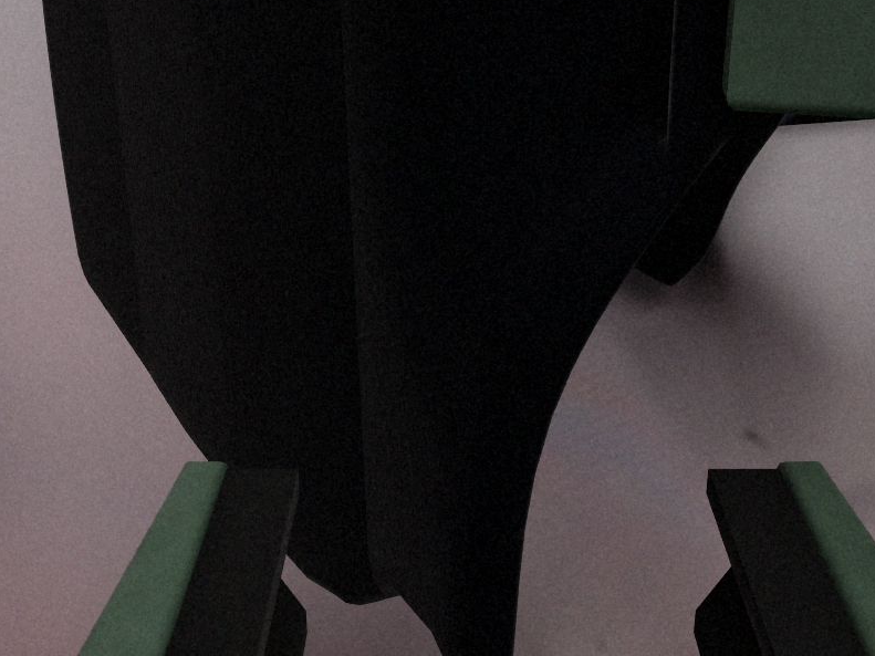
Need to know: does aligning with the spot at pixel (172, 305) require a leftward move of the jaws? Write 1 for yes and 0 for no.
Answer:
1
Need to know: does aligning with the spot at pixel (75, 219) require a leftward move of the jaws? Write 1 for yes and 0 for no.
Answer:
1
Need to know: does aligning with the spot at pixel (312, 163) require a leftward move of the jaws? Write 1 for yes and 0 for no.
Answer:
1
Give the vertical distance between the gripper's pointing direction and the spot at pixel (312, 163) in the hand-mounted camera view. Tell me briefly.
Answer:
Moving 2.7 centimeters up aligns it.
How much farther forward along the gripper's axis is the spot at pixel (172, 305) than the fingertips? Tell me briefly.
Answer:
11.2 centimeters or so.
